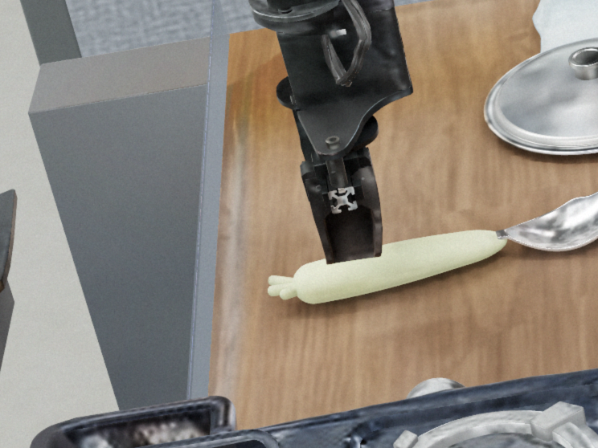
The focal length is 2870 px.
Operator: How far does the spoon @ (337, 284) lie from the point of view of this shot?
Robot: 116.8 cm
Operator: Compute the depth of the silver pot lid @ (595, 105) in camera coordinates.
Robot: 124.2 cm
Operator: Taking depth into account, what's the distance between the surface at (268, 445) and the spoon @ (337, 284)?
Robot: 16.0 cm
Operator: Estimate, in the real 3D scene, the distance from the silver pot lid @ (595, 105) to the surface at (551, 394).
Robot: 25.7 cm
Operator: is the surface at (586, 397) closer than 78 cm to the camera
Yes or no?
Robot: no
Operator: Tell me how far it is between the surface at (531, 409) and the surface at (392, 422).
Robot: 5.0 cm
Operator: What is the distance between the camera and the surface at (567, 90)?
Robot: 125.4 cm
